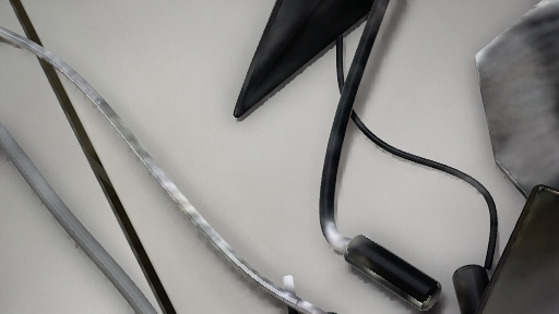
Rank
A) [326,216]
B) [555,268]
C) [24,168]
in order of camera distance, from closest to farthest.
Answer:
[555,268] → [326,216] → [24,168]

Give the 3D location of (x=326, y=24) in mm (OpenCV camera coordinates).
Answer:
(22, -62, 486)

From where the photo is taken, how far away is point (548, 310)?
38.7cm

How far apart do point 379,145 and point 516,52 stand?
0.252 ft

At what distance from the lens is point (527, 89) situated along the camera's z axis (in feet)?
1.522

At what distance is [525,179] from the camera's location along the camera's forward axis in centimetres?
44.4

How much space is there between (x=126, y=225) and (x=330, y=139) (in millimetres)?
850

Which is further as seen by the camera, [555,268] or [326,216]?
[326,216]

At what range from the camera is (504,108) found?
46.1cm

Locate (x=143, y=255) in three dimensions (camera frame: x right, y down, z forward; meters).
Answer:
(-0.164, 0.119, 1.256)

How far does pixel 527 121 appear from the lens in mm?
456

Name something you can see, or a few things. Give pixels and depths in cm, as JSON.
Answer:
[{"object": "light grey cable", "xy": [125, 280], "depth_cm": 44.5}]

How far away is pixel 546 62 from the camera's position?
0.469m

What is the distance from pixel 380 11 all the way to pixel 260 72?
2.44 inches

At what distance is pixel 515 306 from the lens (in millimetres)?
389

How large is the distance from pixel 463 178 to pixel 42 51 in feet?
0.706

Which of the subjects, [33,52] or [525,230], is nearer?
[525,230]

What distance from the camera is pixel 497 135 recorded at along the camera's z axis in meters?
0.455
